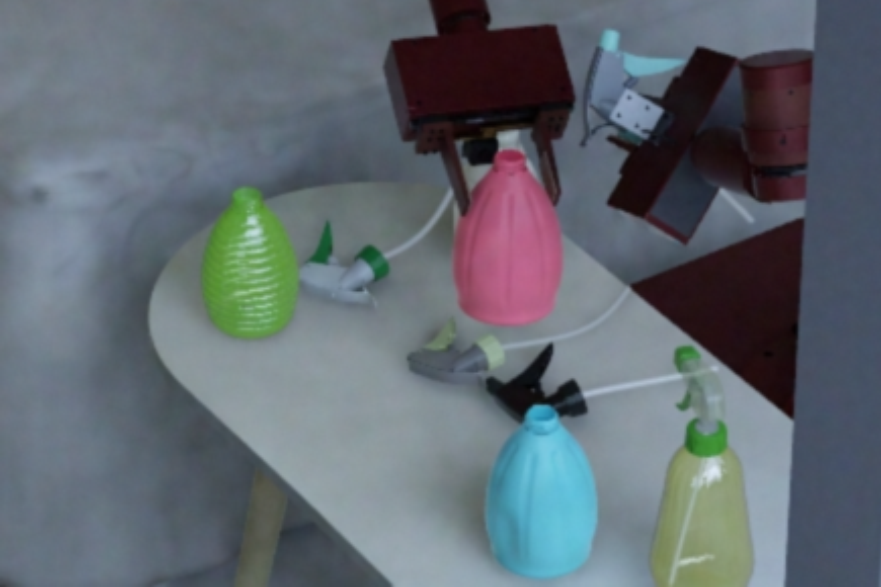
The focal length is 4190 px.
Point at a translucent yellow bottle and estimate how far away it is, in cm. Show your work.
Position in the image: (707, 547)
Endpoints: (658, 515), (748, 515)
Apparent size = 748 − 658 = 90 px
True size ≈ 7.1 cm
Distance = focal length × true size ÷ apparent size = 4190 × 7.1 ÷ 90 = 330.5 cm
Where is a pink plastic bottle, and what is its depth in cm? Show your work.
Position in the image: (497, 274)
Endpoints: (507, 149), (507, 325)
Apparent size = 325 − 149 = 176 px
True size ≈ 14.3 cm
Distance = focal length × true size ÷ apparent size = 4190 × 14.3 ÷ 176 = 340.4 cm
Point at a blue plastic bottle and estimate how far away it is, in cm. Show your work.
Position in the image: (557, 521)
Endpoints: (541, 404), (541, 578)
Apparent size = 578 − 404 = 174 px
True size ≈ 14.2 cm
Distance = focal length × true size ÷ apparent size = 4190 × 14.2 ÷ 174 = 341.9 cm
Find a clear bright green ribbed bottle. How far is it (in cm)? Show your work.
Position in the image: (262, 245)
Endpoints: (250, 186), (250, 339)
Apparent size = 339 − 186 = 153 px
True size ≈ 13.5 cm
Distance = focal length × true size ÷ apparent size = 4190 × 13.5 ÷ 153 = 369.7 cm
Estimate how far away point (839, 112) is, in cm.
154.1
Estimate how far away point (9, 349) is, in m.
3.851
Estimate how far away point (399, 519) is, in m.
3.410
